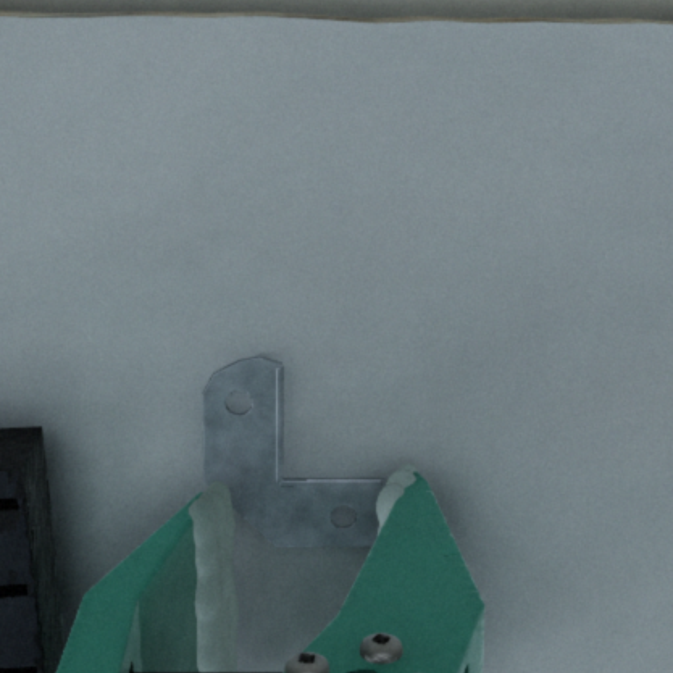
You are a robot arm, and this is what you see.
What distance is the spot at (473,31) from the camera at? Reply in plain English. 18.3 cm from the camera.
How distant is the spot at (39,436) from the spot at (623,351)? Reply in plain English. 9.8 cm
So is the spot at (286,45) further from the camera than 13 cm, would you say? Yes.
distance camera the spot at (242,259)
Reply in plain English. I'd say 19.3 cm.
For this image, determine the depth of the spot at (665,357). Reply in plain English. It's roughly 20.3 cm from the lens.
